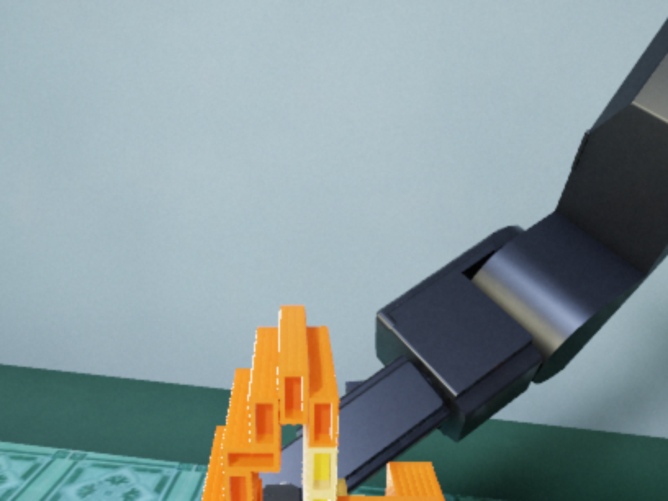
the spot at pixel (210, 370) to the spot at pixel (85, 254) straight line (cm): 58.6
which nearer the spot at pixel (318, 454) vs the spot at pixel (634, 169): spot at pixel (318, 454)
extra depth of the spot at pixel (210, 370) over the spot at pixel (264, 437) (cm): 175.5
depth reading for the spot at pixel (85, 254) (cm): 188.0
